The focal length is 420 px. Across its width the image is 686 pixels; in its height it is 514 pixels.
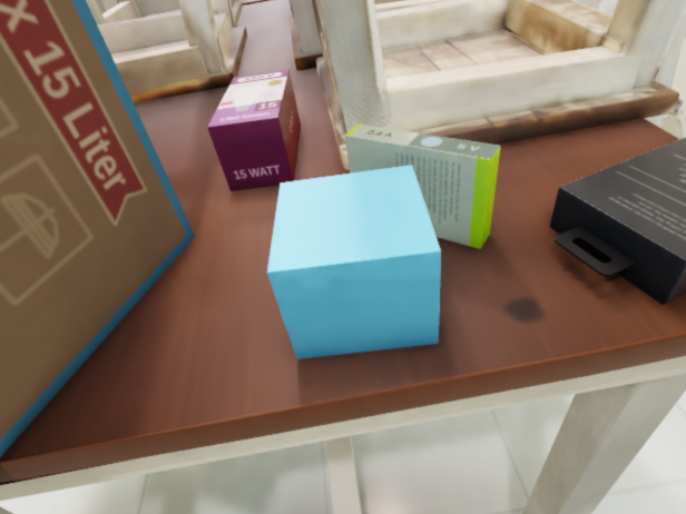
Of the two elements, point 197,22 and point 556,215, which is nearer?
point 556,215

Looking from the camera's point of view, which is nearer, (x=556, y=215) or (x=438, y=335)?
(x=438, y=335)

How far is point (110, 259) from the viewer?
28.4 centimetres

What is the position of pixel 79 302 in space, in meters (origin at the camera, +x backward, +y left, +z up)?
(-0.266, 0.168, -0.029)

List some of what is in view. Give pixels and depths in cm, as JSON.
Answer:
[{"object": "light blue small box", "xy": [374, 250], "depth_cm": 20.7}]

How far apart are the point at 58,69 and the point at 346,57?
0.703 ft

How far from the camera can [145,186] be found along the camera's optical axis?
30.6 cm

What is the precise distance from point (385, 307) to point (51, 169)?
0.206 meters

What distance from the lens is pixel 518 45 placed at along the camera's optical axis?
56.9 cm

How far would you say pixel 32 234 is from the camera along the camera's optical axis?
23.3cm

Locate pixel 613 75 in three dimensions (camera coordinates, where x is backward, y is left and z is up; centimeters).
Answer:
(-40.5, -26.3, 17.7)

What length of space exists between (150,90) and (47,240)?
50.2 centimetres

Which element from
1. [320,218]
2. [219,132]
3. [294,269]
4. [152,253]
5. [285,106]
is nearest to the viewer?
[294,269]

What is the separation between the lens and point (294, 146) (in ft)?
1.448

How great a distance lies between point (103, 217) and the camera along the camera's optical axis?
0.901 ft

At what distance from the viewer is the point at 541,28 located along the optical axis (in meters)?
0.519

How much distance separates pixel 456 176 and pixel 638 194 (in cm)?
11.8

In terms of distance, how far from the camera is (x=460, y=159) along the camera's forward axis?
0.268m
